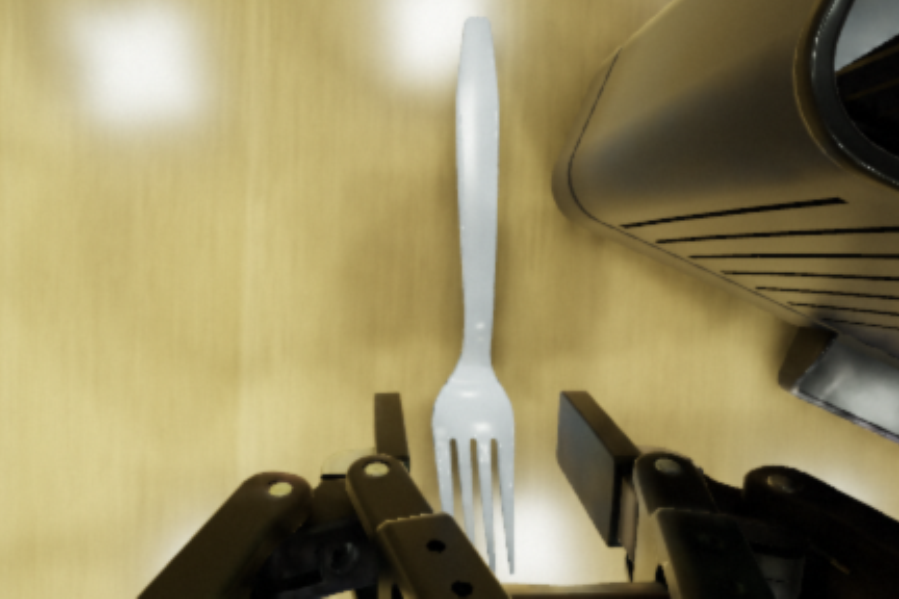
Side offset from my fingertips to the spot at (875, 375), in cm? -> Maybe 12.4 centimetres right.
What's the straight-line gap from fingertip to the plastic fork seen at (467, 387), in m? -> 0.021 metres, roughly.
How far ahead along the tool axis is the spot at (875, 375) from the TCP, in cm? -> I'd say 1.7 centimetres.
